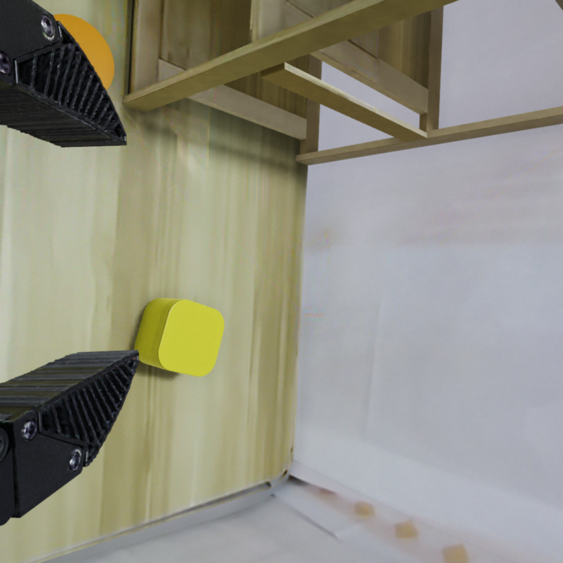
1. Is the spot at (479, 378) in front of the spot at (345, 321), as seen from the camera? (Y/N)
Y
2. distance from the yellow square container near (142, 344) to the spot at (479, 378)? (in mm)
274 millimeters
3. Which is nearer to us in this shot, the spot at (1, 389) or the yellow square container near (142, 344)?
the spot at (1, 389)
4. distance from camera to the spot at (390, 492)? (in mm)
452 millimeters
